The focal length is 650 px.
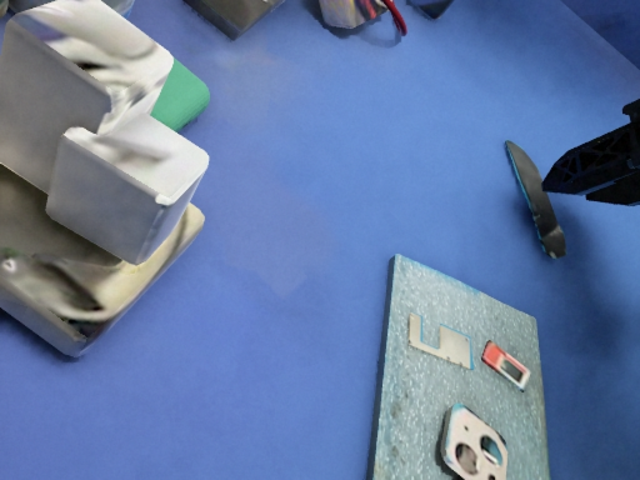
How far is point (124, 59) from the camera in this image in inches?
7.68

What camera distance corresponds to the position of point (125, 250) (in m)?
0.233

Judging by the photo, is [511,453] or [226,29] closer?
[511,453]

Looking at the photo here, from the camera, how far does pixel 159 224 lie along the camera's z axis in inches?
8.56

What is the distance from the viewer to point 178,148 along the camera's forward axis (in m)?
0.214

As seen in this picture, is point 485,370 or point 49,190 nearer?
point 49,190

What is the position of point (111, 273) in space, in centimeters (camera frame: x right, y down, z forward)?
(-7.8, 1.2, 24.1)

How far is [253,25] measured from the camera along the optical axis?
39.3 centimetres

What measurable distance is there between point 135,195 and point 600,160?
0.277 m

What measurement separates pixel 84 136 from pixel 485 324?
238 millimetres

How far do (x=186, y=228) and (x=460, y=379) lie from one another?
15.8 cm

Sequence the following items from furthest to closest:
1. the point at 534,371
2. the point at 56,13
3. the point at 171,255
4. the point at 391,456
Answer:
the point at 534,371 → the point at 391,456 → the point at 171,255 → the point at 56,13

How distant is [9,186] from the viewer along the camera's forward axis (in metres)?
0.237

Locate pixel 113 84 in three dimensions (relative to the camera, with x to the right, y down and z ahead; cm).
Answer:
(-6.0, -4.5, 18.9)

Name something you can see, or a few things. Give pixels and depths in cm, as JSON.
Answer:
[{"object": "dark gray blade", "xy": [553, 248], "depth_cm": 42.9}]

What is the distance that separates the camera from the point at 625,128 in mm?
366

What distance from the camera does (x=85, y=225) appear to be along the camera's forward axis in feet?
0.753
